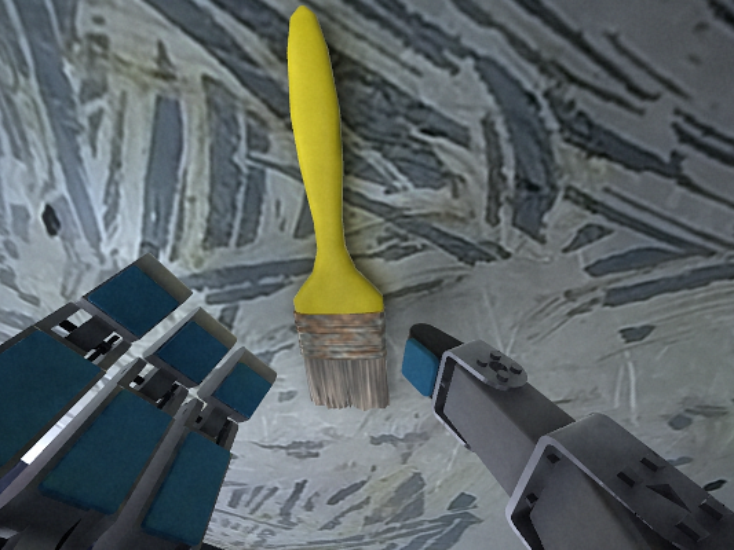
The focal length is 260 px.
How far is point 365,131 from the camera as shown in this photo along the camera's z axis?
0.396ft

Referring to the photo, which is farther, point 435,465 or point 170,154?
point 435,465

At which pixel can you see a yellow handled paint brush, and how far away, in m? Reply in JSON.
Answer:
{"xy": [338, 373], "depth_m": 0.163}

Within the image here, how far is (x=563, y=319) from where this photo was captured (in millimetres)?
154

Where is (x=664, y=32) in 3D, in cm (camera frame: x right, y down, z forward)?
(11.0, -9.0, 10.5)

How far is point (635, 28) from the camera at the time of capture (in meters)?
0.104

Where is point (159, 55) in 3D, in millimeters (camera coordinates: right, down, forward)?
(-93, -97, 113)

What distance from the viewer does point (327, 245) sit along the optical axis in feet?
0.428

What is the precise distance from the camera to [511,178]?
0.414 ft

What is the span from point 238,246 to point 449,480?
0.805ft

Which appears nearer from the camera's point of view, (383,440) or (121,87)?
(121,87)

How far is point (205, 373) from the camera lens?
0.116m

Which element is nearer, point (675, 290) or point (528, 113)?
point (528, 113)

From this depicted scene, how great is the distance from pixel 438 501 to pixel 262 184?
29.1cm

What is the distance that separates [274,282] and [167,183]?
7.6cm

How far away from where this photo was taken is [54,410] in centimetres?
7.4

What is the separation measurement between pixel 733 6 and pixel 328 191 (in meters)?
0.160

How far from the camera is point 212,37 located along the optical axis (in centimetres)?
11.0
